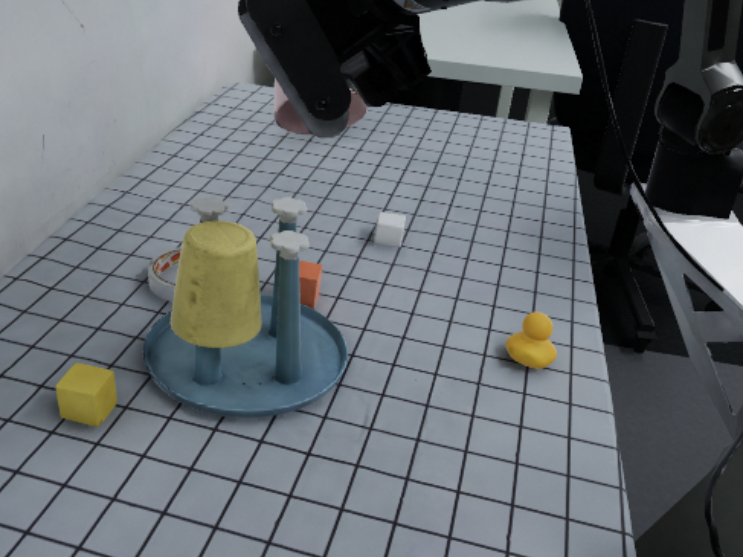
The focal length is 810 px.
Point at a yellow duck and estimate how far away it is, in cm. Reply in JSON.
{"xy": [534, 342], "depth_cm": 74.2}
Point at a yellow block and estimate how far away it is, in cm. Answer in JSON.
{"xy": [78, 386], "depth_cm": 62.5}
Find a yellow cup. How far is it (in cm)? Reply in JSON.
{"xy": [231, 296], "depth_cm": 62.6}
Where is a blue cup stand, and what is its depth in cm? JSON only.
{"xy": [276, 365], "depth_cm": 69.4}
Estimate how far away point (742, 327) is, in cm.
88.1
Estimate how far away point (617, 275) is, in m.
2.254
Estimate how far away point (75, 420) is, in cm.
63.8
